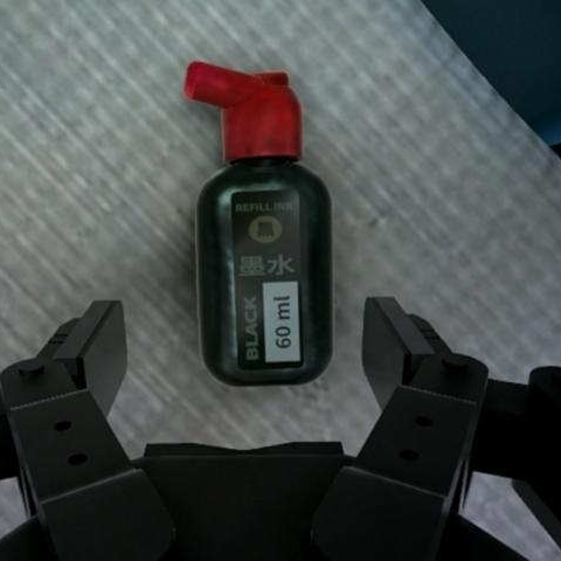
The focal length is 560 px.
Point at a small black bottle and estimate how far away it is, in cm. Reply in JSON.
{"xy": [264, 282], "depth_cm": 18.7}
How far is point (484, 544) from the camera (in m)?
0.067
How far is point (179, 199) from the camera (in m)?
0.213
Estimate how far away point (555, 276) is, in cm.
21.5
